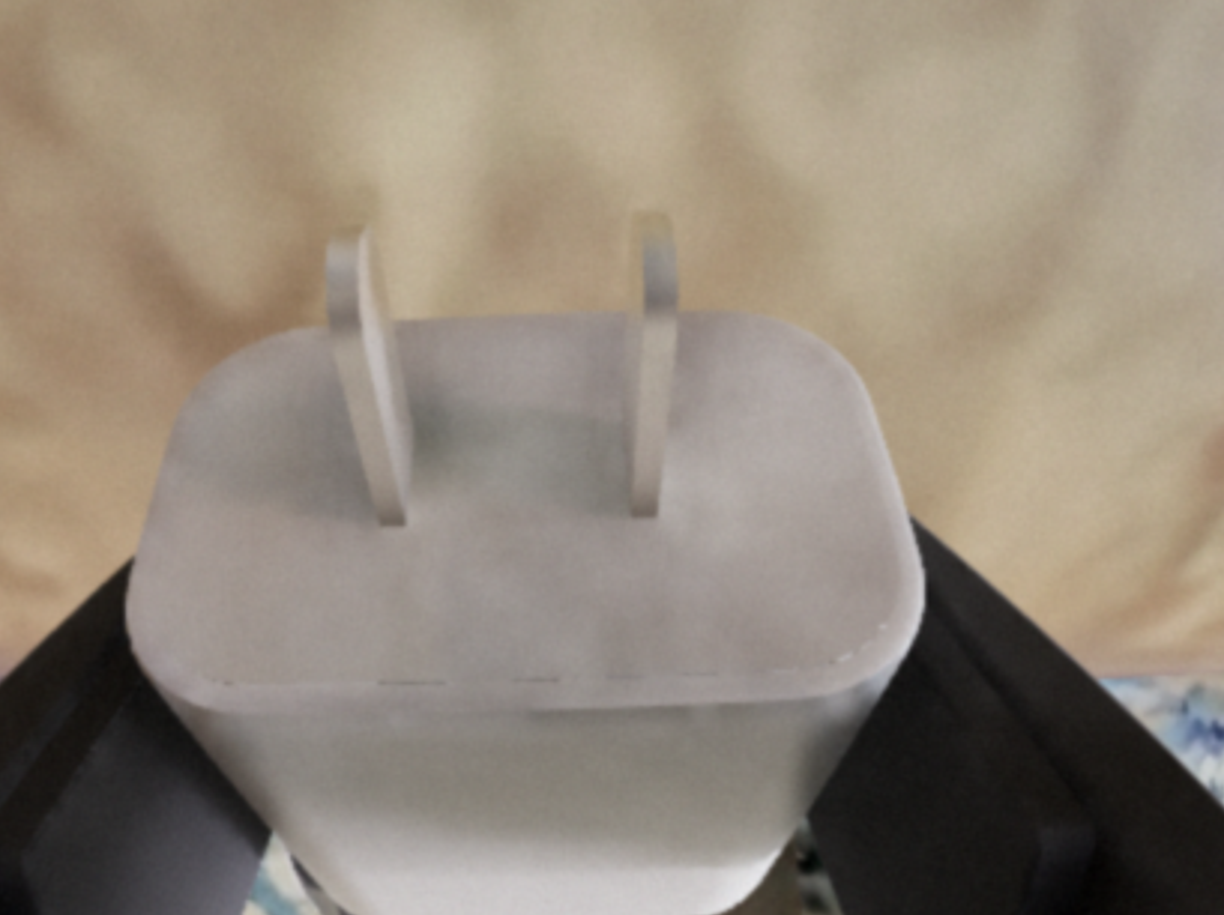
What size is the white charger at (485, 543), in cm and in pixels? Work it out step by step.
Real span ≈ 4.4 cm
Endpoints: (247, 347), (807, 809)
Apparent span = √((807 - 247)² + (809 - 347)²) = 726 px
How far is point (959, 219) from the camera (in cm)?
16.2
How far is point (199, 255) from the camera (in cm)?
16.8
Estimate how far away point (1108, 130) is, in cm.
14.2
